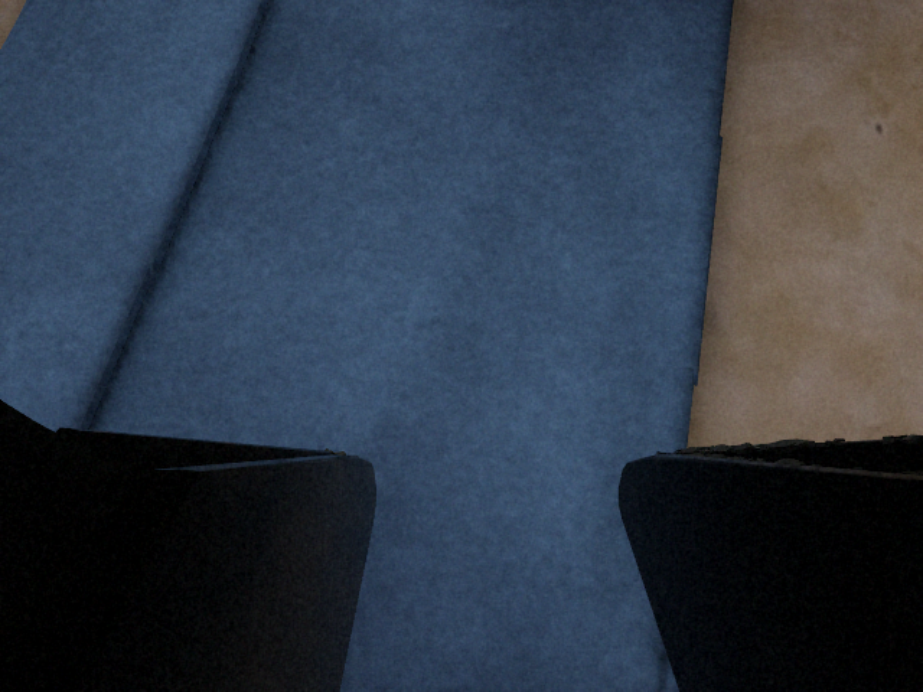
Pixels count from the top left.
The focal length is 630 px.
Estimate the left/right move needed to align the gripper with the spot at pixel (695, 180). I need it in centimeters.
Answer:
Right: 6.8 centimeters
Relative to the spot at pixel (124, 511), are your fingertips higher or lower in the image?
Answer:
Higher
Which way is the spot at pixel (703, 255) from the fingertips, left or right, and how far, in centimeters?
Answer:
Right: 6.7 centimeters
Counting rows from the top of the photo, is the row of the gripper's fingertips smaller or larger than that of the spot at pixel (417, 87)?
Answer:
Larger
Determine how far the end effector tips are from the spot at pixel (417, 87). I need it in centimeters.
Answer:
14.8 centimeters
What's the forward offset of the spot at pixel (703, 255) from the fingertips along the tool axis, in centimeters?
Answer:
9.3 centimeters
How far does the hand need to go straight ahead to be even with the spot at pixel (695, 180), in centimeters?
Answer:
11.3 centimeters
